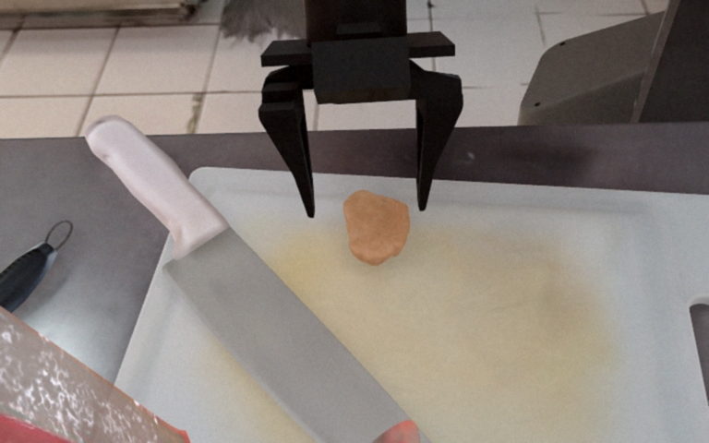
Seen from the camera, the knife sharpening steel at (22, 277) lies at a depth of 42.9 centimeters.
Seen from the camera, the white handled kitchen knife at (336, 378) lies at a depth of 38.0 centimeters.
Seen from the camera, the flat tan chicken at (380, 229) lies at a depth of 43.2 centimeters.
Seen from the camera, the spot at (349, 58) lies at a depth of 31.0 centimeters.
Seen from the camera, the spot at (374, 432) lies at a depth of 36.1 centimeters.
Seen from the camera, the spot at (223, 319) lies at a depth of 40.6 centimeters.
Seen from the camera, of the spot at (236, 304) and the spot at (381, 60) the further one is the spot at (236, 304).
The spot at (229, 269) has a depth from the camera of 42.8 centimeters.
